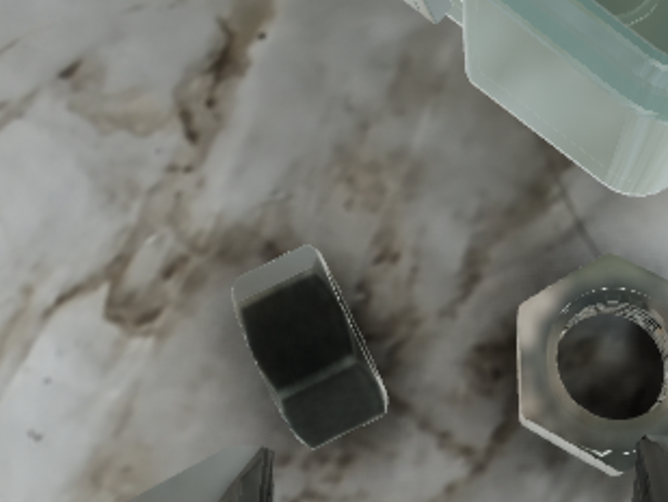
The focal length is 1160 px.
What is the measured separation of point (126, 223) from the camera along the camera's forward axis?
0.540ft

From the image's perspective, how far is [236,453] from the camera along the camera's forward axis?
4.21 inches

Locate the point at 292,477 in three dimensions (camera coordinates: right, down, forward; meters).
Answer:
(-0.005, 0.029, 0.154)

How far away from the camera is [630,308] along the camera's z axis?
144 mm

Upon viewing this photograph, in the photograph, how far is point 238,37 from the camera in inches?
6.65

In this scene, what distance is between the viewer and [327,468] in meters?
0.154

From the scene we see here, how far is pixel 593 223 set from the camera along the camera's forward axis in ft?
0.512

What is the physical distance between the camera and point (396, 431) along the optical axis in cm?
15.3

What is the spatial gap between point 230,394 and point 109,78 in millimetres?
50

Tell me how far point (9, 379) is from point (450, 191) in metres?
0.065

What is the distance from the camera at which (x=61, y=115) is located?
0.170 meters

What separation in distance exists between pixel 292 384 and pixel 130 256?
0.130 ft

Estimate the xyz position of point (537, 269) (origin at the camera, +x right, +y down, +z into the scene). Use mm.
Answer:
(27, 2, 156)

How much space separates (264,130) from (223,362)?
33mm

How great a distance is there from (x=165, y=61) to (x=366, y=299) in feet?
0.153

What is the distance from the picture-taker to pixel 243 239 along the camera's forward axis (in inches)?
6.38

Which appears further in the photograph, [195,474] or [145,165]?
[145,165]

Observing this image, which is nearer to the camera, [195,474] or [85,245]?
[195,474]

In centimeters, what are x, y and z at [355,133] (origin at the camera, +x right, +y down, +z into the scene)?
(0.3, -1.7, 16.3)

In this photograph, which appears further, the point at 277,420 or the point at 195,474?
the point at 277,420
